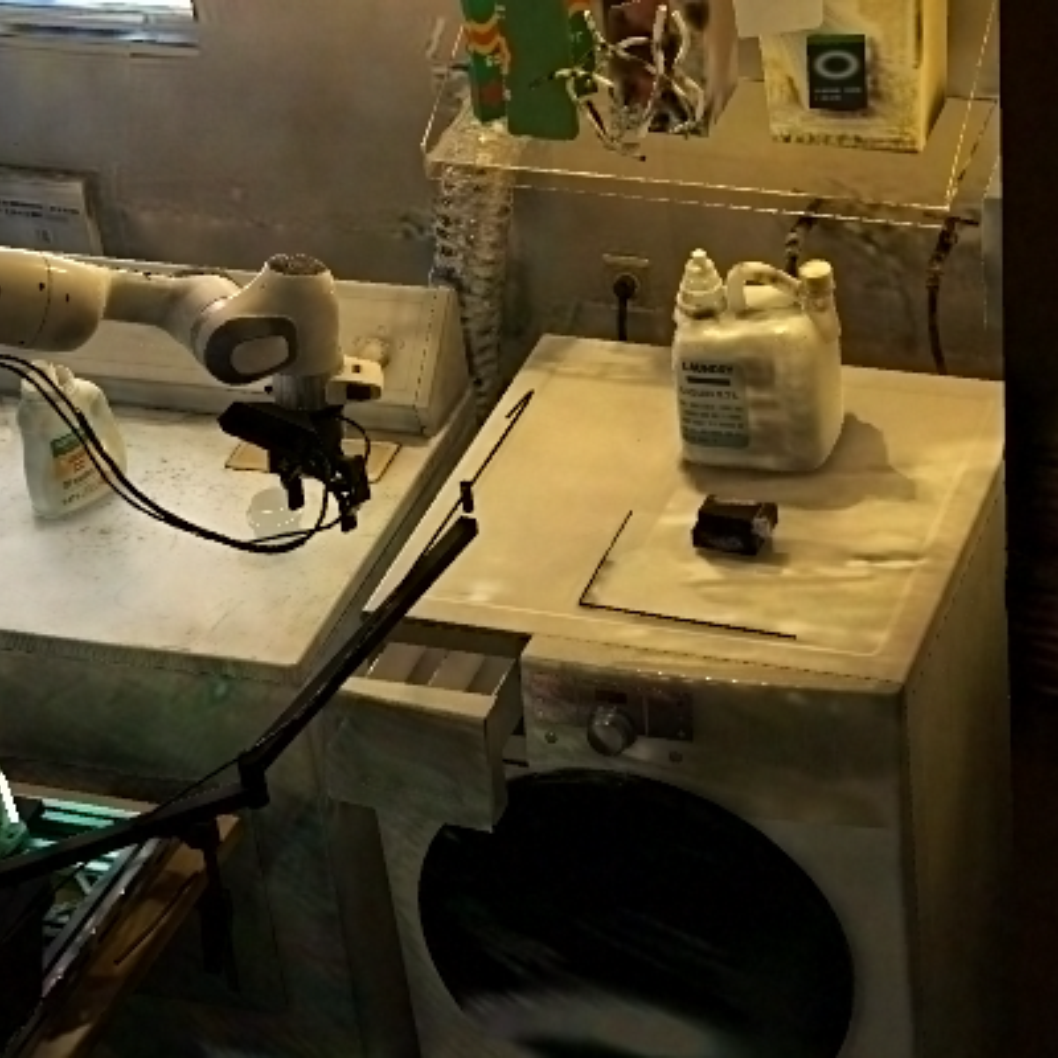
Before I do anything, I need to know how wide the white jug seen at (741, 411) is. Measure in meters. Number only.
0.22
